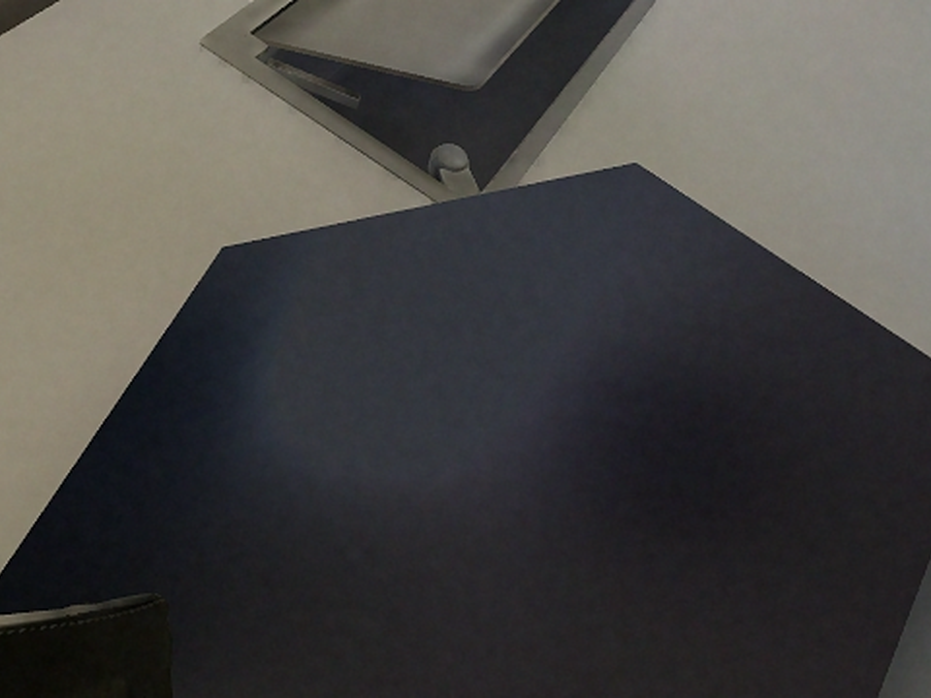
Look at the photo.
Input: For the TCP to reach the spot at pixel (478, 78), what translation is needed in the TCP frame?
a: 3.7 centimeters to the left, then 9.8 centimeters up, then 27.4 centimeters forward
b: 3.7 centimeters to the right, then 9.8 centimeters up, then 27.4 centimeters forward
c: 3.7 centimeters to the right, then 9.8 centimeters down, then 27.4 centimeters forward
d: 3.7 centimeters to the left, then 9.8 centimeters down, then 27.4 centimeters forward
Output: a
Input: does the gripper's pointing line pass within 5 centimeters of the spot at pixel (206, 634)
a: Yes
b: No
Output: b
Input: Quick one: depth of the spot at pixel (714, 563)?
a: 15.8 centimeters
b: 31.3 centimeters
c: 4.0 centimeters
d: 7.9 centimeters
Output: a
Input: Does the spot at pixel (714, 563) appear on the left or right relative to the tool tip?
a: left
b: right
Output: b
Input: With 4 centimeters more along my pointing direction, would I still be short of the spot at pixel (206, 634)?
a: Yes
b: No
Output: a
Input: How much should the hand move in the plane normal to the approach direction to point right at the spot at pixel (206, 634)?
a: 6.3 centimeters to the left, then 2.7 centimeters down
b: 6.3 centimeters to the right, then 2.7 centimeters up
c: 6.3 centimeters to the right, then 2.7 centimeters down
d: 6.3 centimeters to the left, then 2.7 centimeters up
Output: a
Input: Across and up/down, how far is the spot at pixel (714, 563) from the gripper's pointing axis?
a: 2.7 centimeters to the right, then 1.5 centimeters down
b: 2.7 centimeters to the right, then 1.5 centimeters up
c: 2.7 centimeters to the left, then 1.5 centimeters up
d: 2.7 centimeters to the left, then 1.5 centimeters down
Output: a
